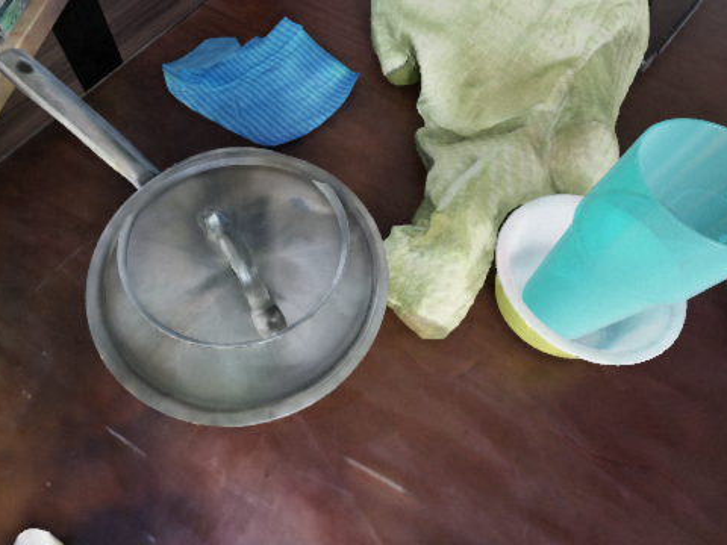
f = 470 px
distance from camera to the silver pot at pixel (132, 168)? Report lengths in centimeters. The silver pot at pixel (132, 168) sits about 32.5 cm away.
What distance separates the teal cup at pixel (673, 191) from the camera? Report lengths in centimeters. I'd estimate 31.3 cm.
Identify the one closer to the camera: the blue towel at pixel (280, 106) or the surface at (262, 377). It looks like the surface at (262, 377) is nearer.
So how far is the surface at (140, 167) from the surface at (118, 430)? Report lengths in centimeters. Estimated: 19.0 cm.
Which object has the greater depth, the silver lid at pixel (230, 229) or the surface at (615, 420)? Probably the surface at (615, 420).
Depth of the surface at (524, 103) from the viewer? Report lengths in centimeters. Approximately 44.7 cm.
